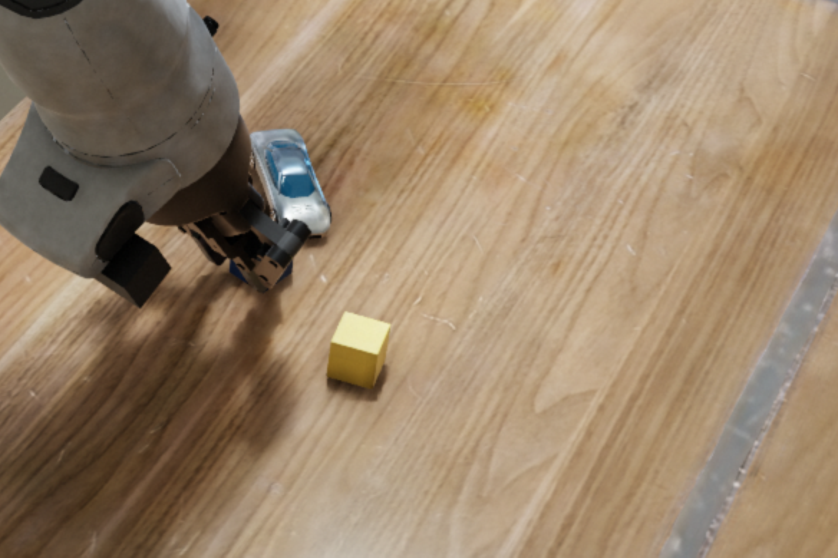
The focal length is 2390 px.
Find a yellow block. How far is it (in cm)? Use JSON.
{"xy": [353, 352], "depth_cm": 125.0}
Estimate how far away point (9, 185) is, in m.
1.127
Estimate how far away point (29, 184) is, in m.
1.122
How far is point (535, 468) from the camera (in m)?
1.231
